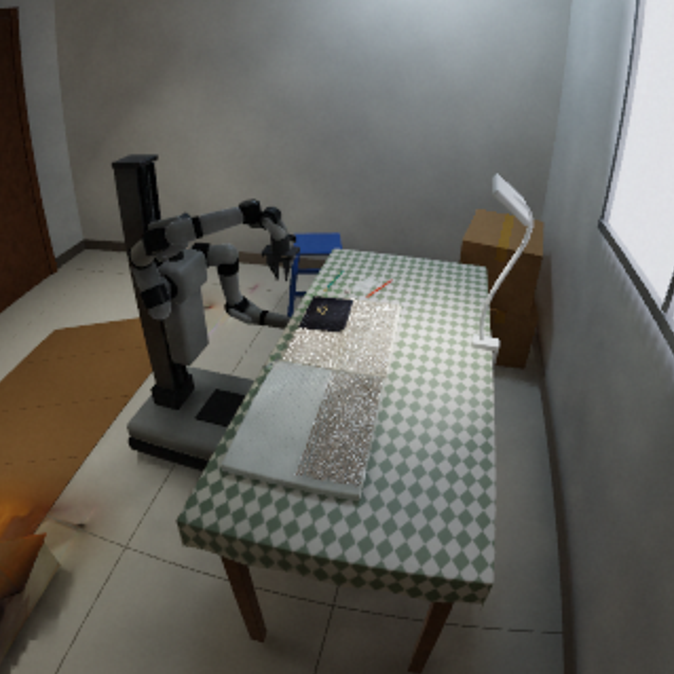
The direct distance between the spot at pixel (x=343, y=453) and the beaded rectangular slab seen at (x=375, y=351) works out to 1.3 feet.
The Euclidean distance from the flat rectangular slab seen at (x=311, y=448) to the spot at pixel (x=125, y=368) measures 5.9 feet.
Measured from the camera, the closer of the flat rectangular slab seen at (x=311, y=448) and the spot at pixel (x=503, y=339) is the flat rectangular slab seen at (x=311, y=448).
